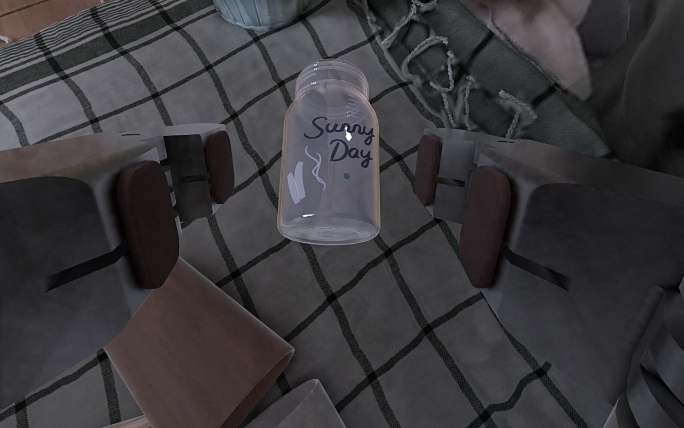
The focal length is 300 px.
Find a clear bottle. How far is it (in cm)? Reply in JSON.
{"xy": [347, 197], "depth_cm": 17.3}
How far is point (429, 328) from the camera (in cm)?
21.6
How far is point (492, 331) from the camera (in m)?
0.217
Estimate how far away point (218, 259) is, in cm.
22.7
